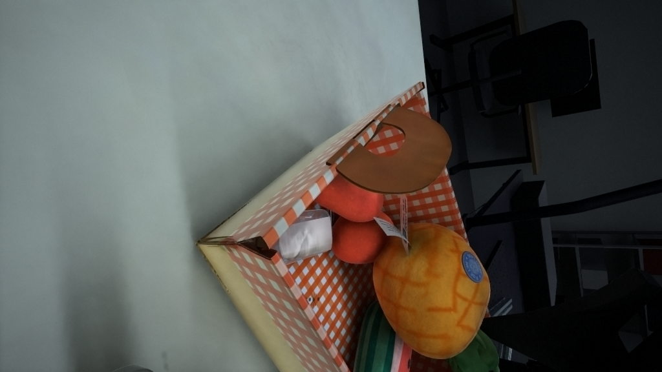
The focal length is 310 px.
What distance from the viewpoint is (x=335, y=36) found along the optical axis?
0.318 meters

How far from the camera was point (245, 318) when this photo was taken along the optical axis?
7.88 inches

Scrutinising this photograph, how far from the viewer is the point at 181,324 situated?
0.569 feet

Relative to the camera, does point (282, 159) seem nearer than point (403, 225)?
No

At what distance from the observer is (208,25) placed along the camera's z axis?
0.667 ft

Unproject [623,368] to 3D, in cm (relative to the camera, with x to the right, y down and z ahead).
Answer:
(19.6, 12.3, 20.8)

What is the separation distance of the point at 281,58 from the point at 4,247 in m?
0.204

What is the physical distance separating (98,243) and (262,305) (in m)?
0.083

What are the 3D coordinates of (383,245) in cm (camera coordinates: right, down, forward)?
(4.1, 4.7, 24.4)

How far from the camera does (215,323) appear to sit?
0.621 feet

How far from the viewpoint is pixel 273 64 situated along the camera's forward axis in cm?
24.6

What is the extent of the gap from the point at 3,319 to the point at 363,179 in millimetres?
152

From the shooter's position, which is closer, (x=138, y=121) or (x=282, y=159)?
(x=138, y=121)

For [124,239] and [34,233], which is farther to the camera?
[124,239]

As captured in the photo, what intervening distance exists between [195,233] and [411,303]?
149 millimetres

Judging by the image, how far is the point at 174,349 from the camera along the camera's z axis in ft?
0.556

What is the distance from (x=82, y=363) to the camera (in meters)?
0.138

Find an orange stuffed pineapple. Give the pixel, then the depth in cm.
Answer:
(442, 279), 21.1 cm
